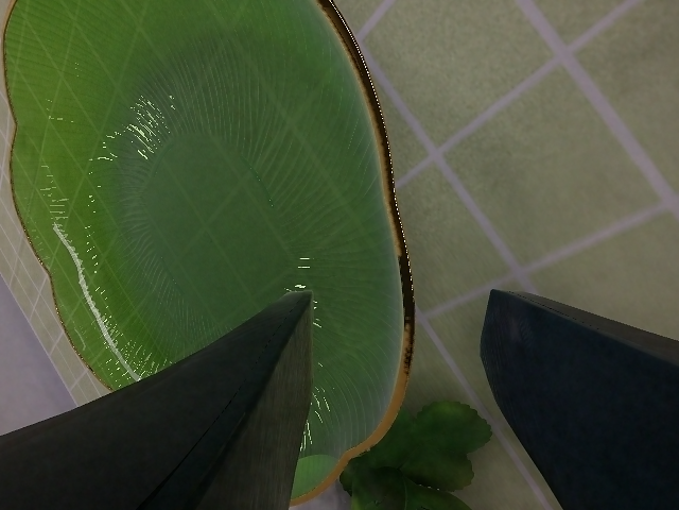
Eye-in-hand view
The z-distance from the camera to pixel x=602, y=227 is 0.090 metres.
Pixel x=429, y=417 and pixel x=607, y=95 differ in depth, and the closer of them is pixel x=607, y=95.
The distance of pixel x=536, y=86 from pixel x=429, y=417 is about 0.113 metres.
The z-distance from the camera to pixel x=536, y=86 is 0.088 metres.
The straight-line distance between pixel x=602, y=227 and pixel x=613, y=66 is 0.041 metres.
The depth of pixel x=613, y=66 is 0.080 metres.
